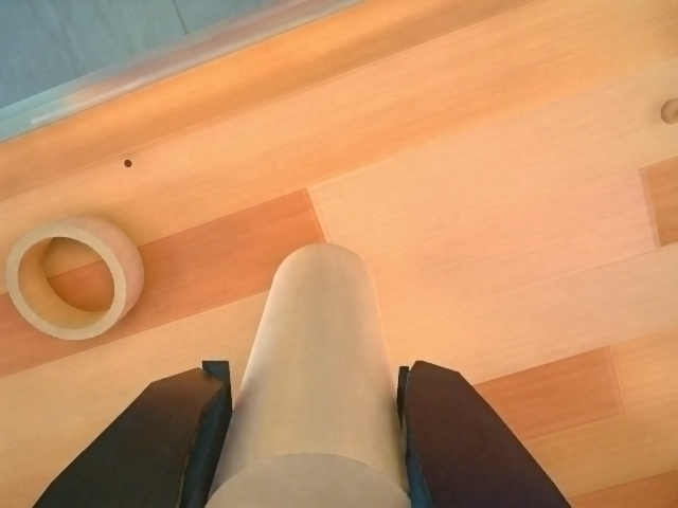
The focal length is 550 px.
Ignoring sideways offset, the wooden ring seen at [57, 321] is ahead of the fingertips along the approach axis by 90 mm.
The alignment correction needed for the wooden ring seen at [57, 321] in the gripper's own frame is 94 mm left and 23 mm down.
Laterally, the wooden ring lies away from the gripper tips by 94 mm left.
